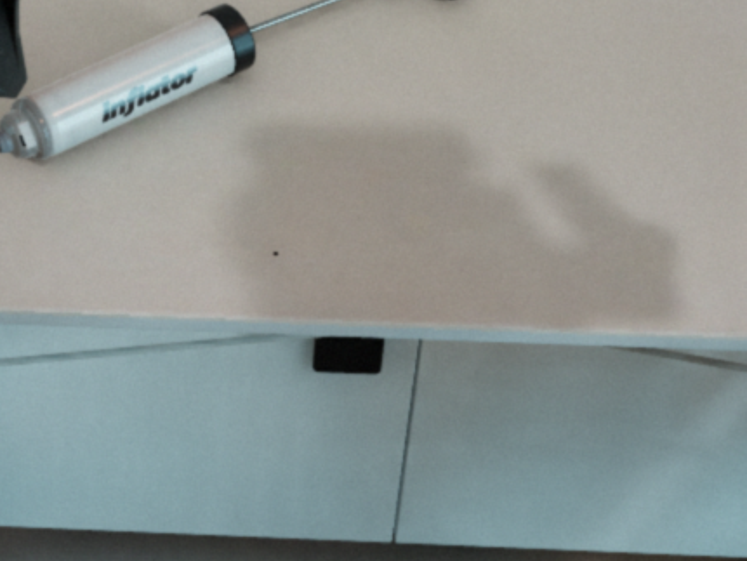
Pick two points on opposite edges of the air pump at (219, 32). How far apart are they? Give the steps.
Physical size ≈ 3.7 cm
Edge pixels: (210, 8), (235, 74)
Size in pixels = √((235 - 210)² + (74 - 8)²) = 71 px
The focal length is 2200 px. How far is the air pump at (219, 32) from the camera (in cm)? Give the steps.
Depth = focal length × physical size / size in pixels = 2200 × 3.7 / 71 = 114.6 cm
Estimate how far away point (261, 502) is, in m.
1.84
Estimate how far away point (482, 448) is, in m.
1.78
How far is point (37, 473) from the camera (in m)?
1.83
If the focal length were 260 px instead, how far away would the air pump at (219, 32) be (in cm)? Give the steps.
Depth = focal length × physical size / size in pixels = 260 × 3.7 / 71 = 13.5 cm
